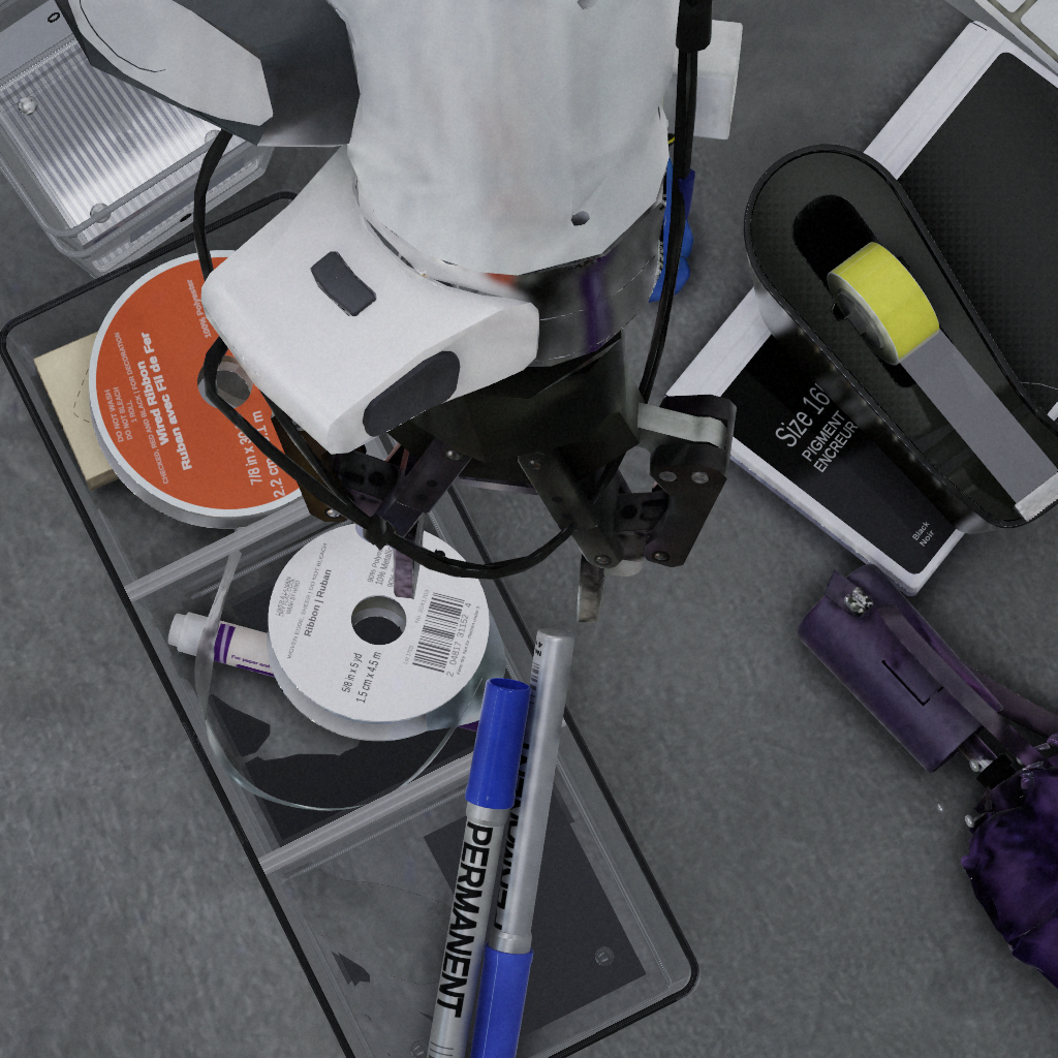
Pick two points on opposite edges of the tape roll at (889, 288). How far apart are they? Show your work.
Actual size ≈ 4.1 cm
Opposite edges: (847, 258), (917, 344)
Size in the image = sqrt((917 - 847)^2 + (344 - 258)^2) = 111 px
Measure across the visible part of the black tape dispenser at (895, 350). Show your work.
Actual size ≈ 15.8 cm
Opposite edges: (772, 163), (1012, 527)
Size in the image = sqrt((1012 - 772)^2 + (527 - 163)^2) = 436 px
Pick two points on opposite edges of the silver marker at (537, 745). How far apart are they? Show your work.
Actual size ≈ 11.9 cm
Opposite edges: (508, 952), (555, 629)
Size in the image = sqrt((555 - 508)^2 + (952 - 629)^2) = 326 px
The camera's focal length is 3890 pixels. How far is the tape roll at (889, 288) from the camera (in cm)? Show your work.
Distance from the camera = focal length * actual size / size in the image = 3890 * 4.1 / 111 = 143.7 cm
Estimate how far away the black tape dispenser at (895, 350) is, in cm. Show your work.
Distance from the camera = focal length * actual size / size in the image = 3890 * 15.8 / 436 = 141.0 cm
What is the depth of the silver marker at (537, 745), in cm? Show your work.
Distance from the camera = focal length * actual size / size in the image = 3890 * 11.9 / 326 = 142.0 cm
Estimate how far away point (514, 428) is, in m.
1.127
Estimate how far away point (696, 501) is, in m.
1.181
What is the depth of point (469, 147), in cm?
100.7
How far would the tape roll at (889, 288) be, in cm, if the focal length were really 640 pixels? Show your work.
Distance from the camera = focal length * actual size / size in the image = 640 * 4.1 / 111 = 23.6 cm
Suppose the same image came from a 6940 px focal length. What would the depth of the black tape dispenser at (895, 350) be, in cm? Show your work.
Distance from the camera = focal length * actual size / size in the image = 6940 * 15.8 / 436 = 251.5 cm
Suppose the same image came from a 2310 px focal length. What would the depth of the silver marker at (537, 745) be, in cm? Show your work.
Distance from the camera = focal length * actual size / size in the image = 2310 * 11.9 / 326 = 84.3 cm
